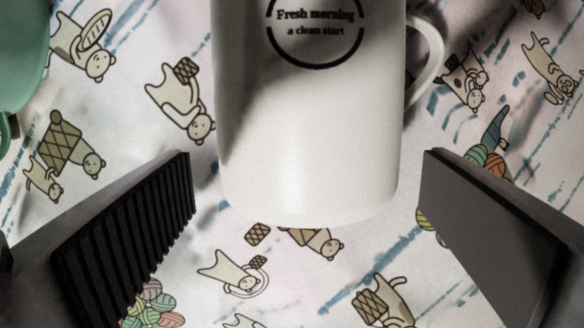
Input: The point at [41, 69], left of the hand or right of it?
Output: Left.
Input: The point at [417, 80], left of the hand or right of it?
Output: Right.
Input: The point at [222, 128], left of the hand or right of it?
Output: Left.
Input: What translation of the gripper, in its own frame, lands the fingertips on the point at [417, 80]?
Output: 0.057 m to the right / 0.031 m up / 0.053 m forward.
